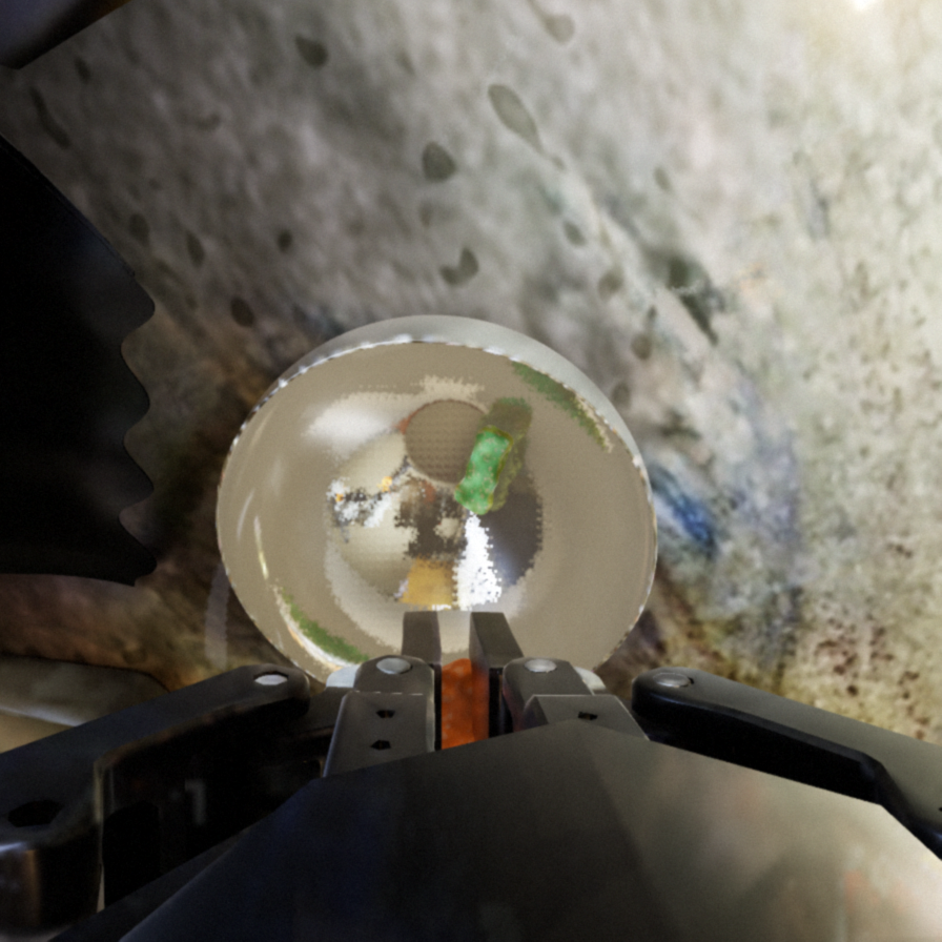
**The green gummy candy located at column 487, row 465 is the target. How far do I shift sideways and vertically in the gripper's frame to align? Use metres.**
Right 0.017 m / up 0.027 m.

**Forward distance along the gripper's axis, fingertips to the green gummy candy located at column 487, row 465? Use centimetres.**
Approx. 11.1 cm.

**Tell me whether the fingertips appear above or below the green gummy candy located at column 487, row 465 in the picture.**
Below.

